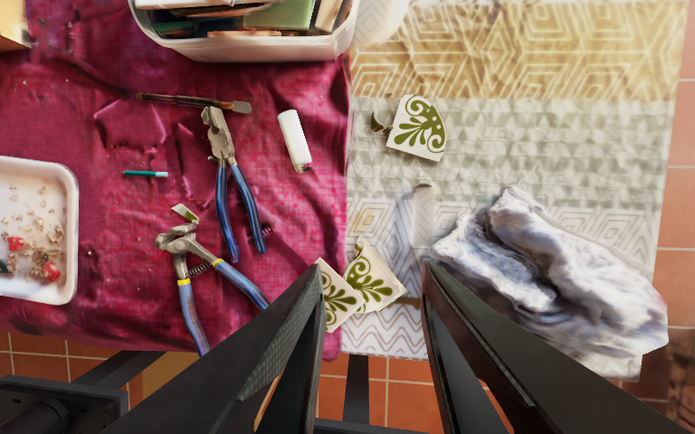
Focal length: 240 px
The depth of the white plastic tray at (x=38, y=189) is 33.8 cm.
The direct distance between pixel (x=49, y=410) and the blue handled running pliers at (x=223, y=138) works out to 47.3 cm.
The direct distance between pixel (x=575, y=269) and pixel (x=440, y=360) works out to 28.1 cm.
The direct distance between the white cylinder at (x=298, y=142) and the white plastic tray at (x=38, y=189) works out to 38.1 cm.
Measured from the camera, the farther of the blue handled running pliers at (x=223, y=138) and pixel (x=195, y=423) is the blue handled running pliers at (x=223, y=138).
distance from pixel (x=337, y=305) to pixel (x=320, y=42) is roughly 30.6 cm
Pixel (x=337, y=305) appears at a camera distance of 31.4 cm.
